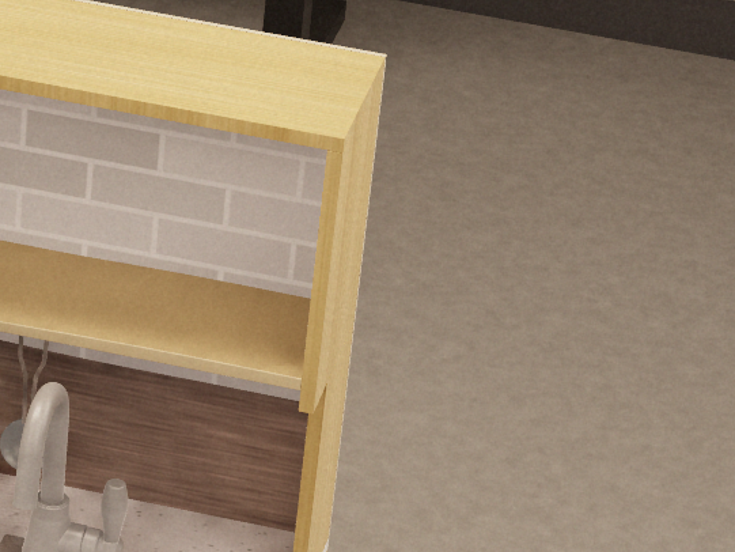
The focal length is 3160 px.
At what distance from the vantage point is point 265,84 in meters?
2.39

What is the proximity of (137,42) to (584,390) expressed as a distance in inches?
71.96

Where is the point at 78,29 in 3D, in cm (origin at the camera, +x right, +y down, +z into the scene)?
(-22.4, -19.1, 244.7)

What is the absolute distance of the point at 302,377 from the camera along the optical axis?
2427mm

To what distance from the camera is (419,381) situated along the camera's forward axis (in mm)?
4149

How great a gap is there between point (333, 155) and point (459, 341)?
1.93 metres

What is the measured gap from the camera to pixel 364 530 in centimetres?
382.1

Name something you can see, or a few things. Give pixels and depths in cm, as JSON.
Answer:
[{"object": "tap spout", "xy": [45, 441], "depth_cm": 251.8}]

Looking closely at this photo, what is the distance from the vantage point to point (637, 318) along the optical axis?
4362 mm

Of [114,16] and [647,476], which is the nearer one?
[114,16]

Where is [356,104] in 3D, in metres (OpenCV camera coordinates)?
(-0.008, -0.129, 2.381)

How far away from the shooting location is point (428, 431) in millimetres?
4040

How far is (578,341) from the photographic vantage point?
4287 millimetres

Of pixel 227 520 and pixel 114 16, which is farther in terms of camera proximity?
pixel 227 520

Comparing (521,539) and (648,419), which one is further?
(648,419)

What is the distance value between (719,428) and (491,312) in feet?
1.27

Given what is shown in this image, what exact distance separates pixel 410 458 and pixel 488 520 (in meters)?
0.16

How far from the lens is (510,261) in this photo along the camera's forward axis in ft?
14.67
